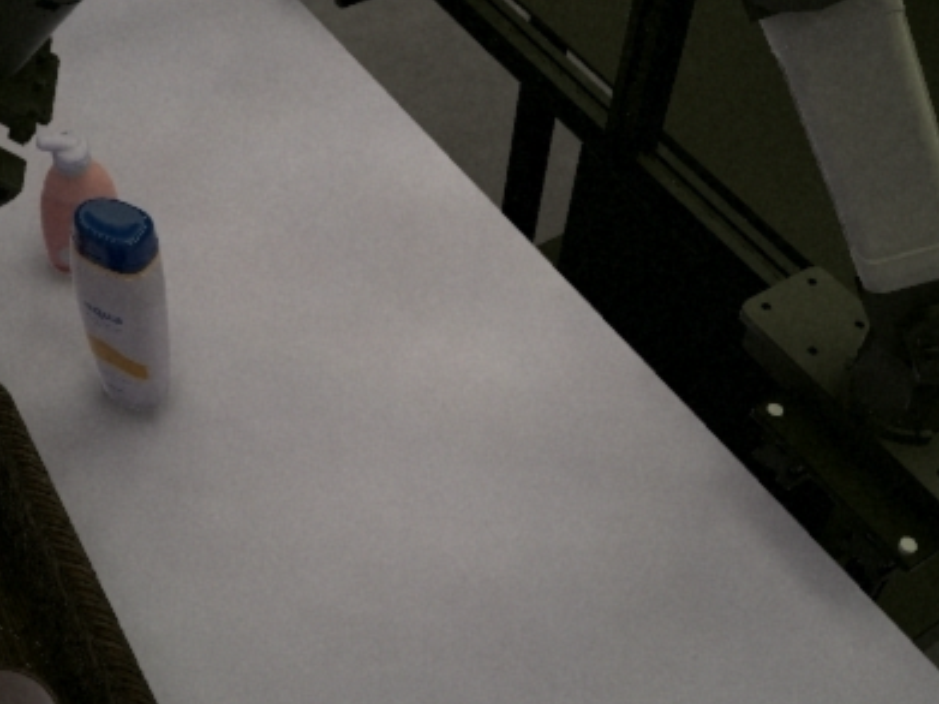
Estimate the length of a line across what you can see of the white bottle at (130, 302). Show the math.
Real span ≈ 5.5 cm
Edge pixels: (79, 310), (167, 297)
Apparent span = √((167 - 79)² + (310 - 297)²) = 89 px
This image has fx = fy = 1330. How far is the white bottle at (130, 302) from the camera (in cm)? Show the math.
Depth = focal length · real span / apparent span = 1330 · 5.5 / 89 = 82.2 cm
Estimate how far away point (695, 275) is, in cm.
125.9
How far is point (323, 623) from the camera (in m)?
0.74
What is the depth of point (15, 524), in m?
0.73
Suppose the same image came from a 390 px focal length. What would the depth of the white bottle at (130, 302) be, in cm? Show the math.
Depth = focal length · real span / apparent span = 390 · 5.5 / 89 = 24.1 cm
